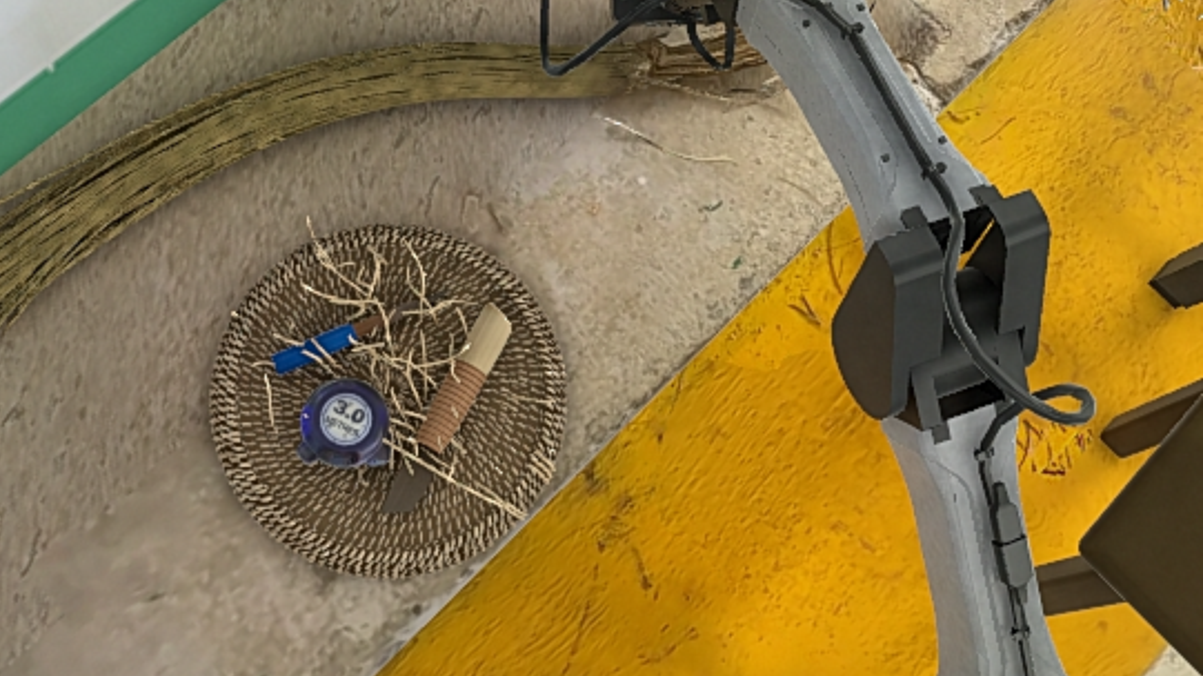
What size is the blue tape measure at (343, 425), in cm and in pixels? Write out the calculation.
Physical size ≈ 5.7 cm
Endpoints: (343, 378), (343, 466)
Apparent size = 466 − 378 = 88 px
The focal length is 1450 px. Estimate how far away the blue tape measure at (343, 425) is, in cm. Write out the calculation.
Distance from the camera = focal length × physical size ÷ apparent size = 1450 × 5.7 ÷ 88 = 93.9 cm
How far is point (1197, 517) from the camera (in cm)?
108.8
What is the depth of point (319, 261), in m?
1.02
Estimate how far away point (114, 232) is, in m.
1.01
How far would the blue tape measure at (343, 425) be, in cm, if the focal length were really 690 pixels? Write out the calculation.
Distance from the camera = focal length × physical size ÷ apparent size = 690 × 5.7 ÷ 88 = 44.7 cm
